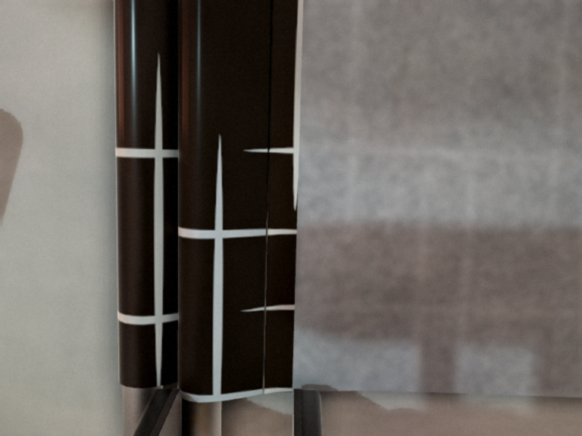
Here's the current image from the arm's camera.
* **camera range to the spot at [338, 55]:** 5.9 inches
* **depth reading for the spot at [190, 362]:** 6.0 inches
* **the spot at [473, 316] camera distance:** 6.3 inches
* **distance camera to the spot at [136, 54]:** 5.7 inches
* **point-to-point distance the spot at [50, 178]–the spot at [395, 381]:** 4.4 inches
